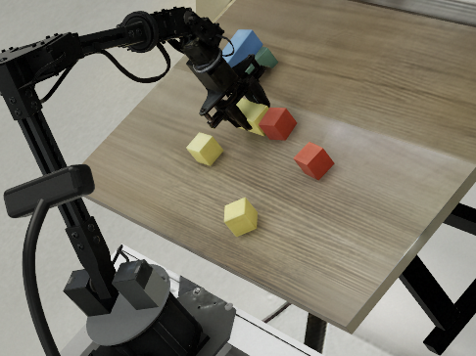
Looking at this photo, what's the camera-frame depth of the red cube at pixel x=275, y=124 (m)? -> 1.77 m
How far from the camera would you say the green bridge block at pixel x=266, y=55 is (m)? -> 1.90 m
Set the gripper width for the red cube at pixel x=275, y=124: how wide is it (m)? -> 0.04 m
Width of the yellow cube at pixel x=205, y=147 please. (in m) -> 0.04 m
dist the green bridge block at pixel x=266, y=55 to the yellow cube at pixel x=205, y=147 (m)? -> 0.16 m
